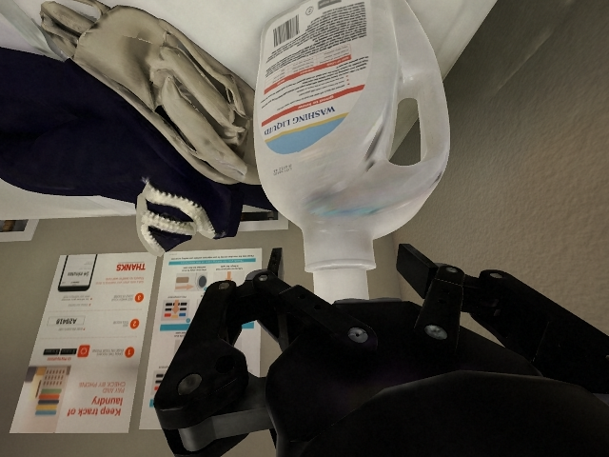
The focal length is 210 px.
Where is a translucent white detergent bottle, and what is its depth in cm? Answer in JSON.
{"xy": [311, 151], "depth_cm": 17.3}
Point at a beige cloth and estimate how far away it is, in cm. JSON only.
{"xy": [151, 69], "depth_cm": 24.3}
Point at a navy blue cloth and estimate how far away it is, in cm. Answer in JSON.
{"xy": [51, 146], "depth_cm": 26.6}
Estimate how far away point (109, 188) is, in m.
0.314
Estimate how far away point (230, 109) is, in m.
0.292
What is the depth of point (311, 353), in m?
0.069
